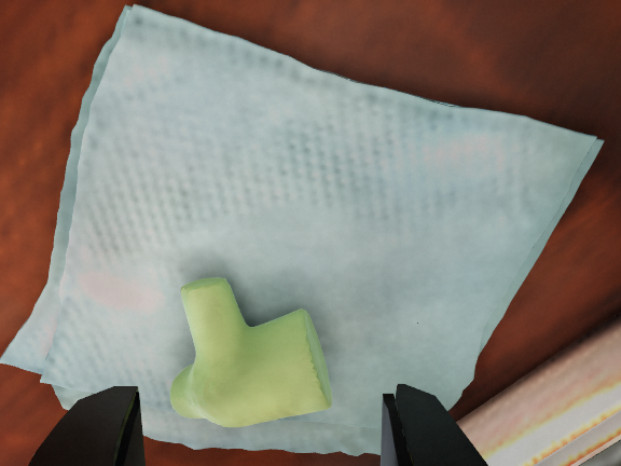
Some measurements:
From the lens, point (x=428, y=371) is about 22.4 centimeters away.
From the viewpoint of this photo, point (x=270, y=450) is 24.6 centimeters away.
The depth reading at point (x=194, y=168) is 18.7 centimeters.
